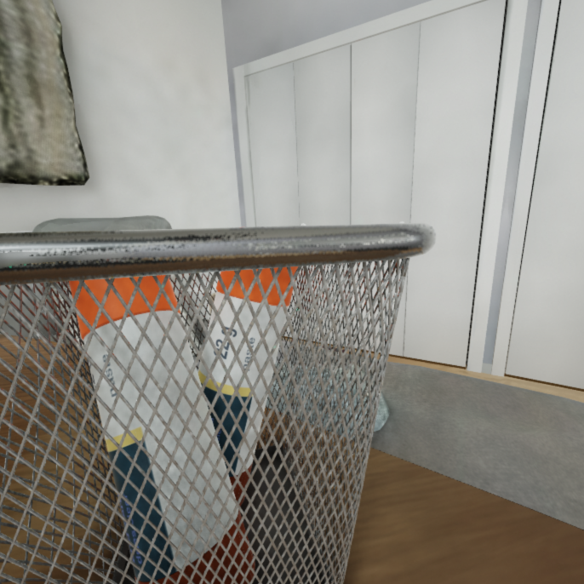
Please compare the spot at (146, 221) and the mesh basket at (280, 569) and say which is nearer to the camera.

The mesh basket at (280, 569).

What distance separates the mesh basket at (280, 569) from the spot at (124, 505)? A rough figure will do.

5 cm.

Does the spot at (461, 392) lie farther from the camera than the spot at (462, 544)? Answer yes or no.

Yes.

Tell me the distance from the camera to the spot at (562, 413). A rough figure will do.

79 cm.

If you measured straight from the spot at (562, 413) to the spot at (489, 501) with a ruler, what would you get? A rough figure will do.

96 cm.

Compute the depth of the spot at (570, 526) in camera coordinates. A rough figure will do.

11 cm.

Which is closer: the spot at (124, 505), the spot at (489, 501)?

The spot at (124, 505).

